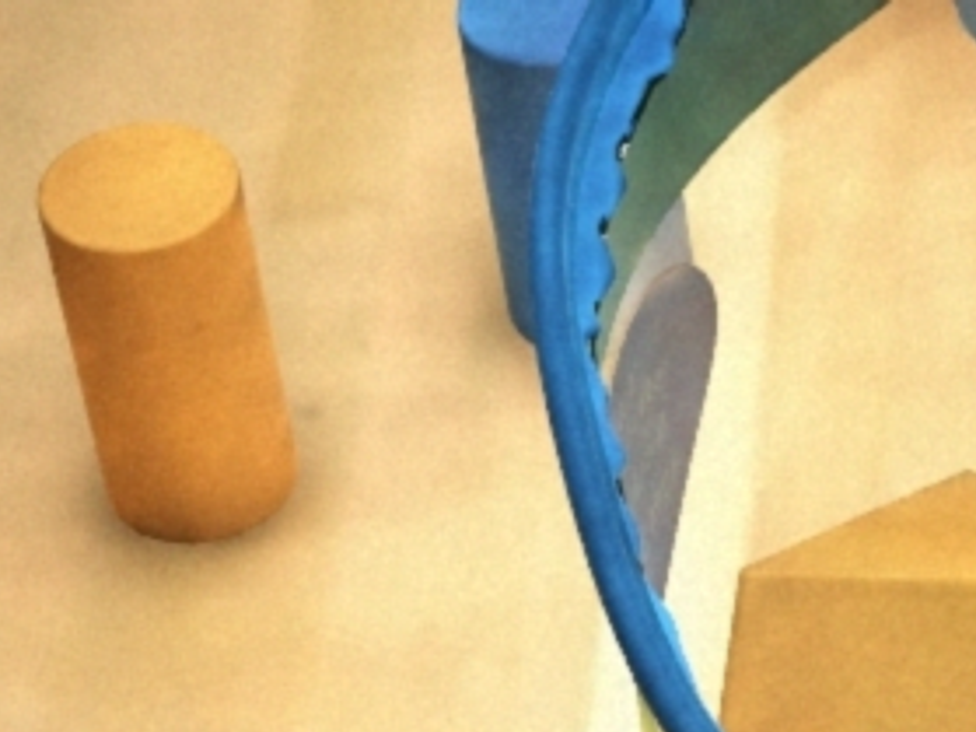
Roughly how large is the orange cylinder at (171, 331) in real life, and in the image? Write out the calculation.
True size ≈ 8.3 cm
Edges: (123, 126), (221, 538)
Size in pixels = sqrt((221 - 123)^2 + (538 - 126)^2) = 423 px
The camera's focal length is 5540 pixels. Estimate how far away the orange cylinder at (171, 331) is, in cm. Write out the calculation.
Depth = focal length * true size / size in pixels = 5540 * 8.3 / 423 = 108.7 cm
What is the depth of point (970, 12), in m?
0.610
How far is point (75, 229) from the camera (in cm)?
102.4
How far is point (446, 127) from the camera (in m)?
1.158
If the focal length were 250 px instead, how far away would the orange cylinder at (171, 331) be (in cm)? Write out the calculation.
Depth = focal length * true size / size in pixels = 250 * 8.3 / 423 = 4.9 cm
